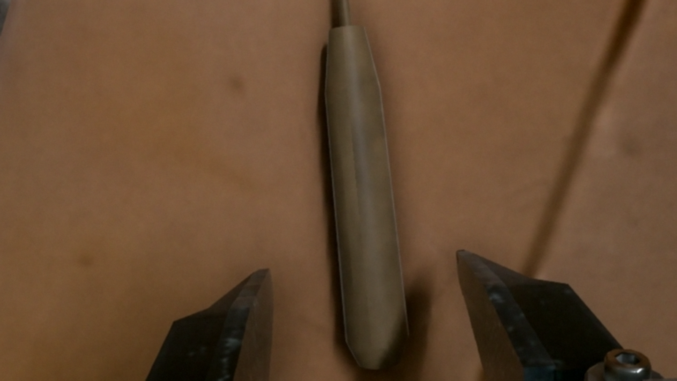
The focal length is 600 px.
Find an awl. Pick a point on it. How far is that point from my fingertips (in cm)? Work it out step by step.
Where the fingertips would meet: pixel (363, 272), depth ≈ 14.2 cm
Awl: pixel (365, 295), depth ≈ 14.5 cm
Forward = object depth - fingertip depth = 14.5 - 14.2 = 0.3 cm
Right of the fingertips ≈ 0.1 cm
Down from the fingertips ≈ 0.6 cm
Distance = √(forward² + right² + down²) = √(0.3² + 0.1² + 0.6²) = 0.7 cm
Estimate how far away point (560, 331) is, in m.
0.091
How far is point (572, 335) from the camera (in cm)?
8.9
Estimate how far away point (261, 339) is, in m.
0.115
